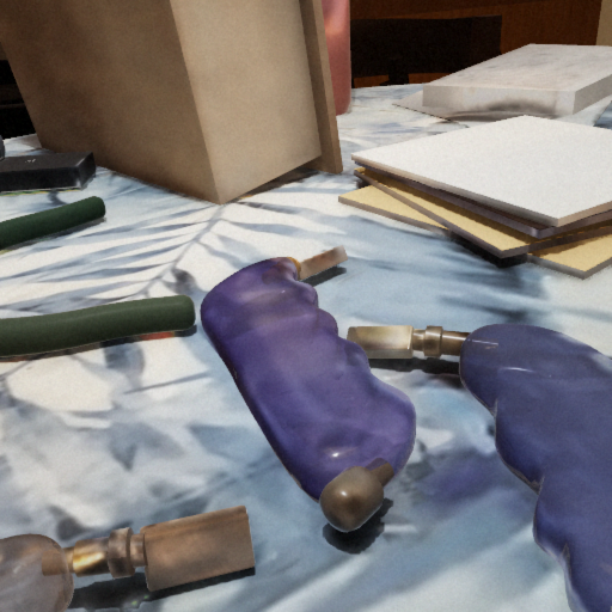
<question>Which of the two, point [207, 142] or the purple glass cutter at pixel [331, 445], is further from the camera? Answer in a sentence.</question>
<answer>Point [207, 142] sits farther back.</answer>
<question>Which of the two, the green-handled nipper pliers at pixel [93, 318] or the white marbled board at pixel [550, 75], is further from the camera? Answer in a sentence.</question>
<answer>The white marbled board sits farther back.</answer>
<question>Which of the two, point [314, 61] or point [601, 112], is further from the camera? Answer in a sentence.</question>
<answer>Point [601, 112] sits farther back.</answer>
